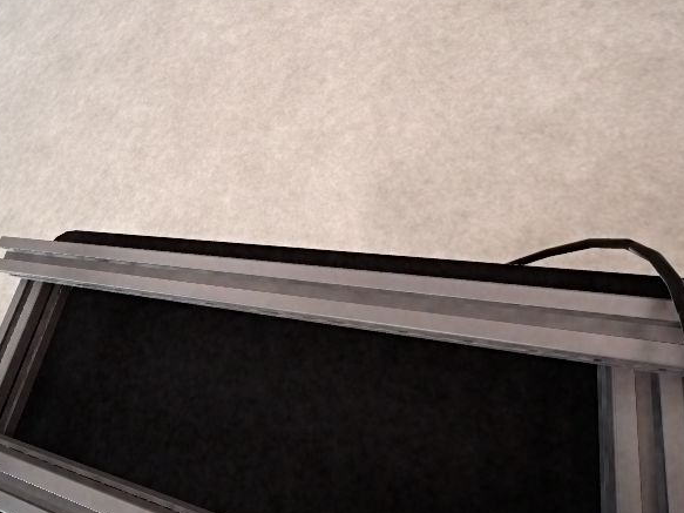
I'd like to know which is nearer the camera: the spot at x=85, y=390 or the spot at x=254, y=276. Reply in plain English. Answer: Should be the spot at x=254, y=276.
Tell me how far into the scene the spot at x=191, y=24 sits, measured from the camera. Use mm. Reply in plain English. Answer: Somewhere near 1336 mm.
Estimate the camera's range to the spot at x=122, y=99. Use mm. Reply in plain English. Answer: Approximately 1313 mm.
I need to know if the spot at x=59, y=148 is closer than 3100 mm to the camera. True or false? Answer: True.
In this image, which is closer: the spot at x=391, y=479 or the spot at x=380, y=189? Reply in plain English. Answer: The spot at x=391, y=479 is closer to the camera.
